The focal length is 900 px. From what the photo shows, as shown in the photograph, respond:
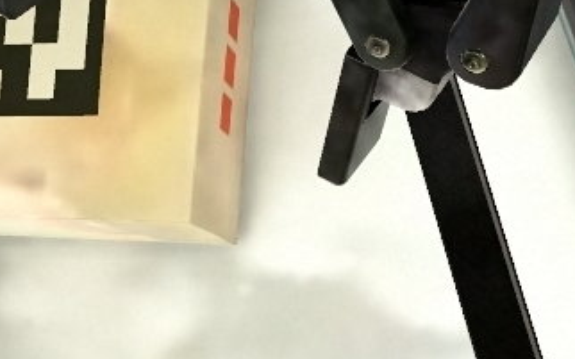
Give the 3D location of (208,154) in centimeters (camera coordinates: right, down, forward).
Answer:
(-2.8, -0.9, 32.9)

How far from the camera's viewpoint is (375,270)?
1.169ft

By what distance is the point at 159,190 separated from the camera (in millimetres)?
317

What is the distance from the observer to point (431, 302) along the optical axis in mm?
349

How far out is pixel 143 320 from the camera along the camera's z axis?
372mm

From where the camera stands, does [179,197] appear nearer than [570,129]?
Yes

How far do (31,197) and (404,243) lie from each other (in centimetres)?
14.1

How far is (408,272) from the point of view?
1.160 feet

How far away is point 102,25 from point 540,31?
0.207 metres

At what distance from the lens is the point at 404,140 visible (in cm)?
36.4

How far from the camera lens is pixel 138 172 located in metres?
0.320

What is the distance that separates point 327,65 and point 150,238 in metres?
0.102

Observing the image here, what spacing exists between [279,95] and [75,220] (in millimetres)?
102

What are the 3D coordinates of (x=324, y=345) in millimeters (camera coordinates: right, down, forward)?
(15, 66, 355)

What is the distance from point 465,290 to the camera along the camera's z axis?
107.8 centimetres

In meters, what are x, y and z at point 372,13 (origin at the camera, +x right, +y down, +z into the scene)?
(0.016, -0.030, 0.164)

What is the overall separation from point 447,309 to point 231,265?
0.089m

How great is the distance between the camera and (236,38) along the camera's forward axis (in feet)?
1.184

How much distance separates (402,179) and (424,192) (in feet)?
0.033
